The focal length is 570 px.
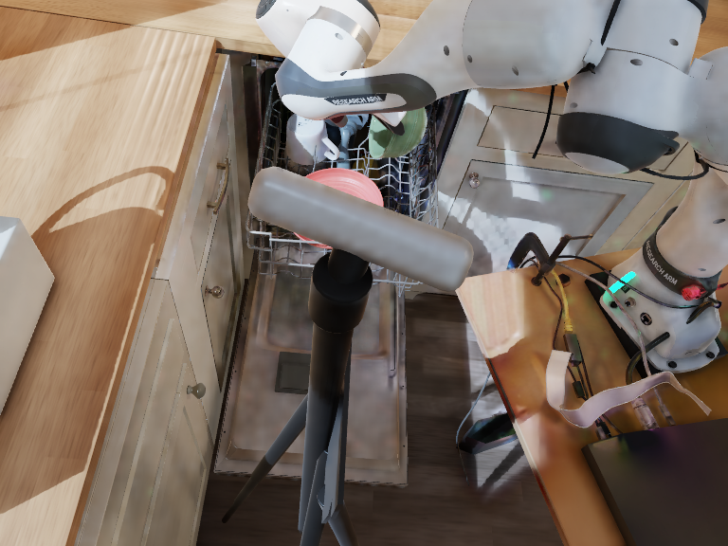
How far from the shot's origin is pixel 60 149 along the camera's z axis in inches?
35.03

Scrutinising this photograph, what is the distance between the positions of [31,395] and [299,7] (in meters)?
0.602

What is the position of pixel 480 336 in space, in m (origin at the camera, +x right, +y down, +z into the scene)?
(0.198, 0.109, 0.974)

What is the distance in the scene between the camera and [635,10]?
557mm

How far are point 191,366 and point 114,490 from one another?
40.2cm

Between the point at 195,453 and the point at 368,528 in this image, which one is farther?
the point at 368,528

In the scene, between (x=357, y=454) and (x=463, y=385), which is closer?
(x=357, y=454)

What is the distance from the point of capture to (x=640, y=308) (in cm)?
97.4

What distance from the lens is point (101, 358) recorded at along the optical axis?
2.356ft

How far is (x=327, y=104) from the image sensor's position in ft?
2.475

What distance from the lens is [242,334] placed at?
147.9 cm

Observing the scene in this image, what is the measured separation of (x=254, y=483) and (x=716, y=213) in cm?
88.0

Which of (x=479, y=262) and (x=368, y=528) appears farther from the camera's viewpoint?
(x=479, y=262)

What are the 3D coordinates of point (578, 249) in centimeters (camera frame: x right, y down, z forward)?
(62.5, -6.8, 166.3)

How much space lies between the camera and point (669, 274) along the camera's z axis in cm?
91.2

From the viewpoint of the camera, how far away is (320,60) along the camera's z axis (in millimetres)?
751

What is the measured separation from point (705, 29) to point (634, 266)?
0.765 m
